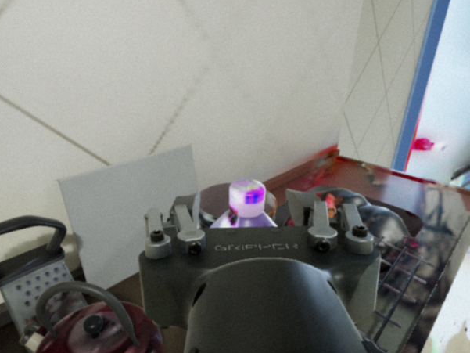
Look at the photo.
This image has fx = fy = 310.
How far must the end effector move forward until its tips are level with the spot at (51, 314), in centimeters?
19.0 centimeters

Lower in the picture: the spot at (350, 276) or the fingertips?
the spot at (350, 276)

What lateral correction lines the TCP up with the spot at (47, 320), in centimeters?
left: 24.4 centimeters

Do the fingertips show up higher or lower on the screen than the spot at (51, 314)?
higher

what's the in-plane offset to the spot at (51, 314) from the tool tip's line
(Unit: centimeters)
left: 28.4 centimeters, down: 26.3 centimeters

